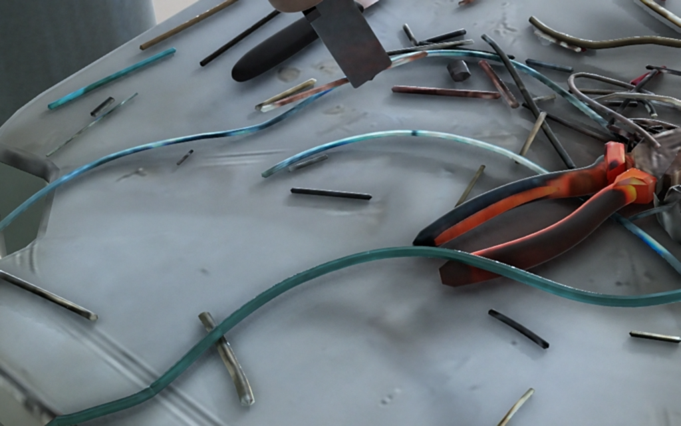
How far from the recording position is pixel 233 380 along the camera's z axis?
0.719 metres

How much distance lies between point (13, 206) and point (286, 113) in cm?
18.5

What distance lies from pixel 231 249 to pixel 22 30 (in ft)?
1.101

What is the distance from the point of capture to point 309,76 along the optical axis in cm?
90.8

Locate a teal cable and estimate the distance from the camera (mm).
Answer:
(593, 299), 694 mm

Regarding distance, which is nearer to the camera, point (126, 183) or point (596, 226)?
point (596, 226)

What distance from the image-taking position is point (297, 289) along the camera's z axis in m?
0.764

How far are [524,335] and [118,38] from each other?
0.487 meters

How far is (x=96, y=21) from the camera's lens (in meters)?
1.060

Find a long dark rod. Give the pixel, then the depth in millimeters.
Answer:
[530, 101], 855 millimeters

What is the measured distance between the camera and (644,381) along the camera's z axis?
69.4cm

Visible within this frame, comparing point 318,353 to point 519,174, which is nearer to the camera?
point 318,353

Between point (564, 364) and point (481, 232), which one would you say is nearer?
point (564, 364)

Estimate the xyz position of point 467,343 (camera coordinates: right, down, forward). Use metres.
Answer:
(0.064, 0.066, 0.723)

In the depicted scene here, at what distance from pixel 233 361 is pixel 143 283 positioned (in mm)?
86

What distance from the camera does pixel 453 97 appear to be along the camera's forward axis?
87.8 centimetres

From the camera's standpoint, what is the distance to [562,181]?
0.785 meters

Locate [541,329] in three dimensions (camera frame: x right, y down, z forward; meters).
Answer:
(0.102, 0.059, 0.726)

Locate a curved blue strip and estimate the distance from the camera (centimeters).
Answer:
[345,140], 84.7 centimeters

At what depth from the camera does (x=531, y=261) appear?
74.8 cm
